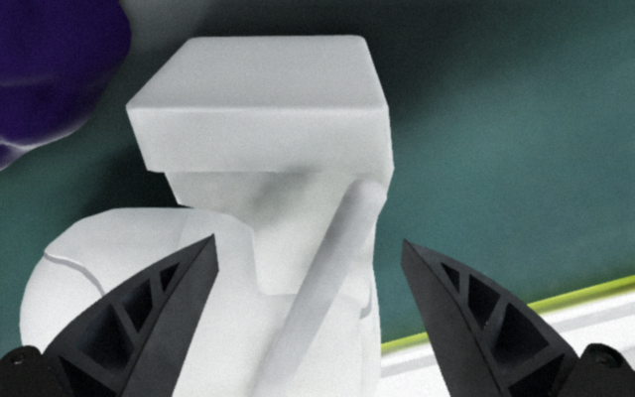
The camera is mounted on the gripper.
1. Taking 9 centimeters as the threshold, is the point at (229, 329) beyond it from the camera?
Yep
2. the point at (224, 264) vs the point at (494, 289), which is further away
The point at (224, 264)
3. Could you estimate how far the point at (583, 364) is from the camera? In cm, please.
9.0 centimeters
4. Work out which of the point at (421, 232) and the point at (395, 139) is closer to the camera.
The point at (395, 139)
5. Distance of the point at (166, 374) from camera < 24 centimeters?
Yep
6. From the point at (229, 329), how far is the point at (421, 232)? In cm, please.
14.4 centimeters
